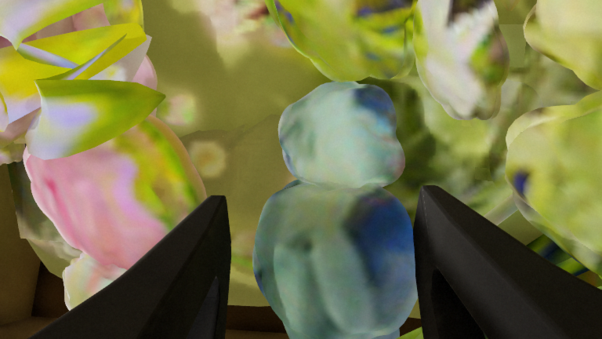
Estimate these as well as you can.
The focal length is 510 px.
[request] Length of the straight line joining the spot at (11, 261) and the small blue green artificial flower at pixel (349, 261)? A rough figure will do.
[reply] From the spot at (11, 261) to the small blue green artificial flower at pixel (349, 261) it is 14 centimetres.
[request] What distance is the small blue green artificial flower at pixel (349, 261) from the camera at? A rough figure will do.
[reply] The camera is separated from the small blue green artificial flower at pixel (349, 261) by 9 centimetres.
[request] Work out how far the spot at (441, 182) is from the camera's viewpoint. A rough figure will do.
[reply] The camera depth at the spot at (441, 182) is 12 centimetres.
